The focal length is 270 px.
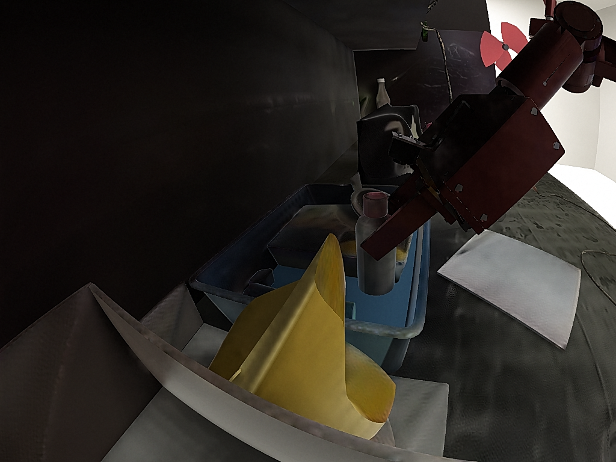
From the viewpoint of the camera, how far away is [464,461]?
0.05m

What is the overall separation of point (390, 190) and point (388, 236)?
266 mm

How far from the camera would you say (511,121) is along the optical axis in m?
0.12

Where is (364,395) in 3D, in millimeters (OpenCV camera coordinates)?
(36, 106, 152)

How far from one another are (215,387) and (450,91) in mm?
1024

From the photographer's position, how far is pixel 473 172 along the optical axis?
135 millimetres

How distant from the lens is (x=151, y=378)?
0.20 meters

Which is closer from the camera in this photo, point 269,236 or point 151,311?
point 151,311

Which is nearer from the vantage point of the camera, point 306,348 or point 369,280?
point 306,348

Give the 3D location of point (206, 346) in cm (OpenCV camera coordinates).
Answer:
(-11.1, 12.5, 26.5)

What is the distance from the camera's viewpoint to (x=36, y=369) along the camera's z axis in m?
0.10

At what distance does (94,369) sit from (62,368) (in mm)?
30

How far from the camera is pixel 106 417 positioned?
0.15 m

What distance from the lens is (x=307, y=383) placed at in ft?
0.39

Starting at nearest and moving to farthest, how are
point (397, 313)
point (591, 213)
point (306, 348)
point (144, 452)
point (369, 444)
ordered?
point (369, 444), point (306, 348), point (144, 452), point (397, 313), point (591, 213)

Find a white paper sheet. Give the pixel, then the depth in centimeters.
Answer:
[493,277], 29.6 centimeters

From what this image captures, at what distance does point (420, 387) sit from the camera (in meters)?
0.19

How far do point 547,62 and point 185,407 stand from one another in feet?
1.38
